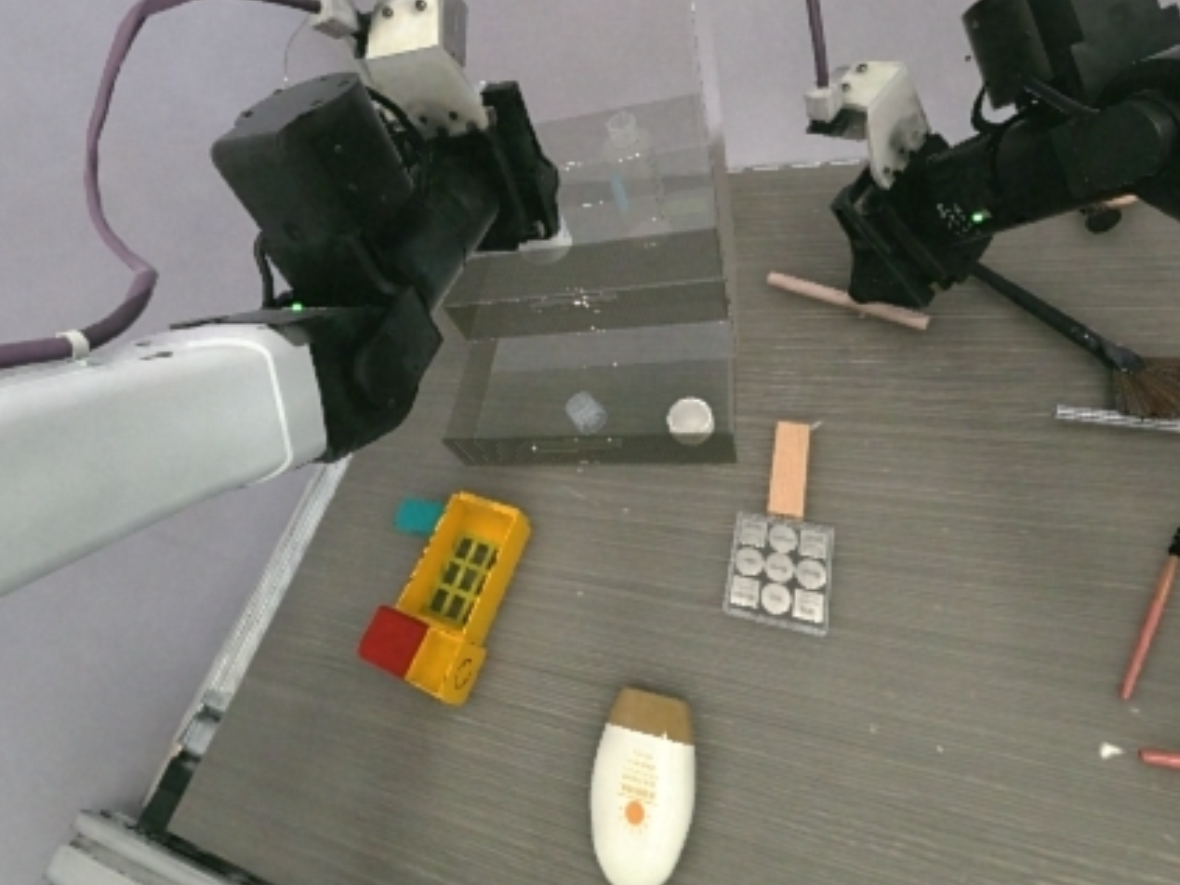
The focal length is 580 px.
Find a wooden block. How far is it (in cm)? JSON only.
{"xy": [790, 489], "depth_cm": 42.3}
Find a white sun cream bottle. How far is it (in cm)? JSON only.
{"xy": [654, 805], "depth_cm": 33.3}
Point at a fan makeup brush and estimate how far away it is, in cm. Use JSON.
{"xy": [1161, 383], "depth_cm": 39.8}
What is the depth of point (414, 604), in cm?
45.2
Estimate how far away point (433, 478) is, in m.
0.533
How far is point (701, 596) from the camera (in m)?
0.412
